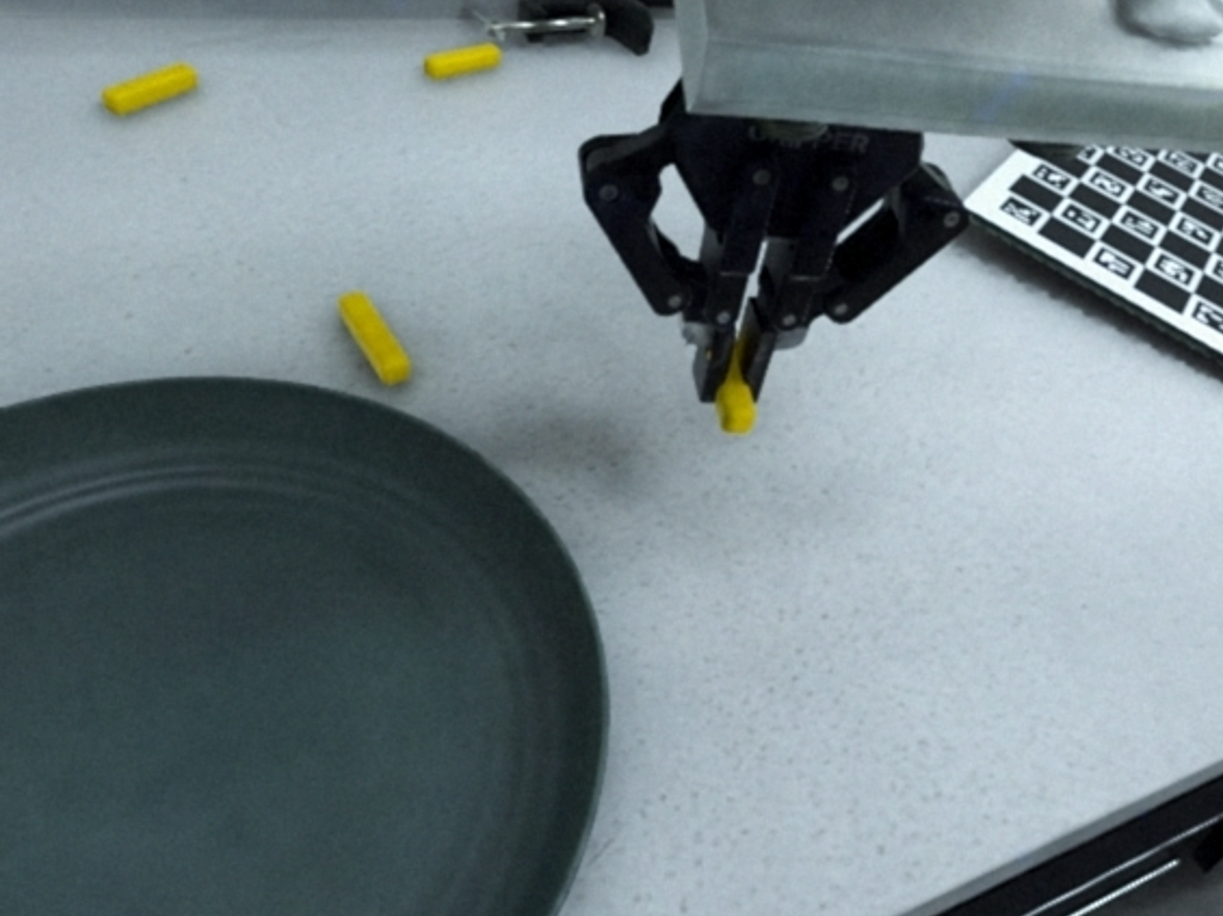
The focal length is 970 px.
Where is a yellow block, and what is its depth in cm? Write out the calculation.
Pixel: (135, 94)
Opposite edges: (104, 105), (196, 72)
Apparent size = √((196 - 104)² + (105 - 72)²) = 98 px
Real size ≈ 5.3 cm
Depth = focal length × real size / apparent size = 970 × 5.3 / 98 = 52.5 cm
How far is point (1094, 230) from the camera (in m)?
0.571
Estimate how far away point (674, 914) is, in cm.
27.6
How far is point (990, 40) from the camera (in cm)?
18.6
